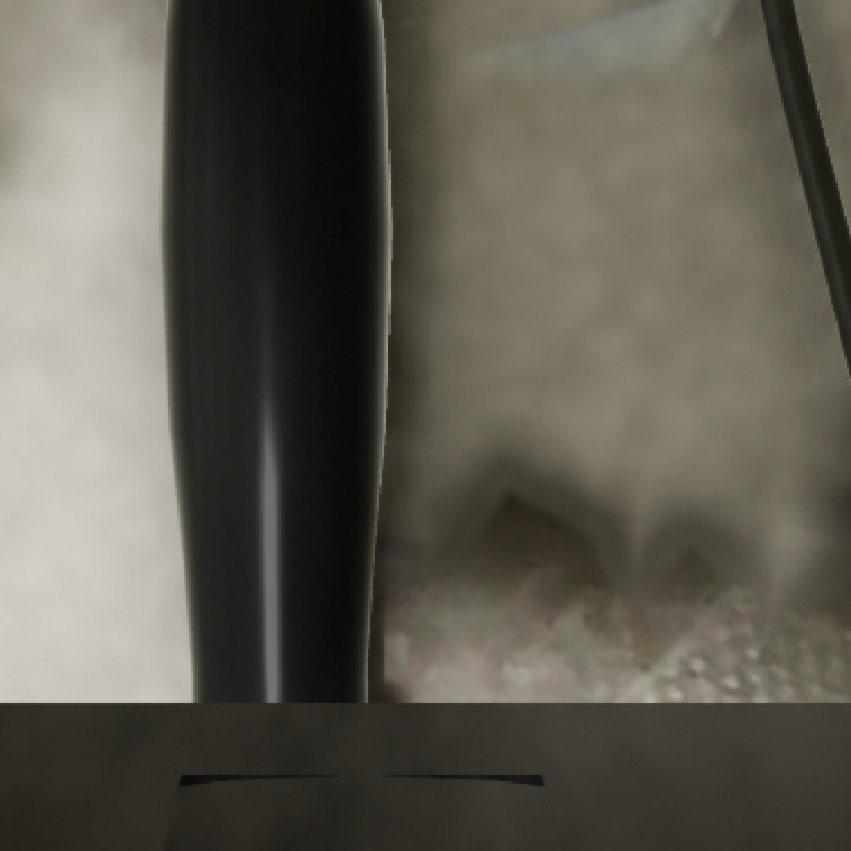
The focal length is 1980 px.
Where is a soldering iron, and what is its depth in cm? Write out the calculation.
Location: (263, 194)
Edges: (162, 159), (387, 159)
Size in the image = 387 - 162 = 225 px
True size ≈ 2.3 cm
Depth = focal length * true size / size in the image = 1980 * 2.3 / 225 = 20.2 cm
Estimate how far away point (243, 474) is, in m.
0.195
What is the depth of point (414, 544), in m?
0.218
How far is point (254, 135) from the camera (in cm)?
19.2
